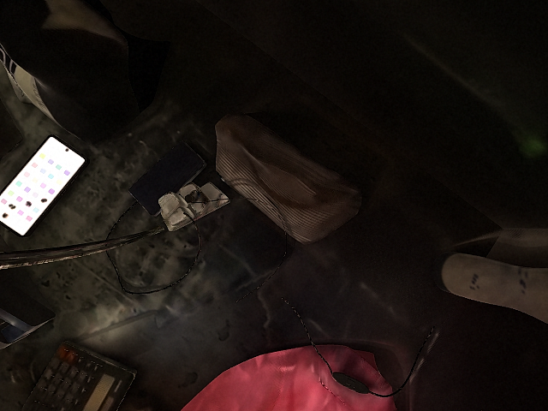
> Estimate the camera's range to the surface at (279, 372). Use centimetres. No need to be exact.
In this image, the depth of the surface at (279, 372) is roughly 44 cm.
> how far is it the smartphone @ (19, 213) to the surface at (53, 88)
Use centimetres. No need to be exact.
The surface at (53, 88) lies at a distance from the smartphone @ (19, 213) of about 24 cm.
> So how much further back is the white charger @ (197, 193) than the brown striped pouch @ (277, 163), then in centimetres? No need to be exact.
The difference in camera distance, the white charger @ (197, 193) minus the brown striped pouch @ (277, 163), is 6 cm.
> Determine whether the smartphone @ (19, 213) or the surface at (545, 311) is closer to the camera.
Of the smartphone @ (19, 213) and the surface at (545, 311), the lower depth value goes to the surface at (545, 311).
> Do you think the surface at (86, 350) or the surface at (322, 178) is closer to the camera?
Of the surface at (86, 350) and the surface at (322, 178), the one in front from the camera's view is the surface at (322, 178).
> How far from the camera would you say the surface at (75, 172) is in centimetres? No need to be exact.
From the lens, the surface at (75, 172) is about 45 cm away.
> How far is the surface at (53, 88) from me, looking through this camera in centimetres? No need to be exact.
The estimated depth of the surface at (53, 88) from the camera is 34 cm.
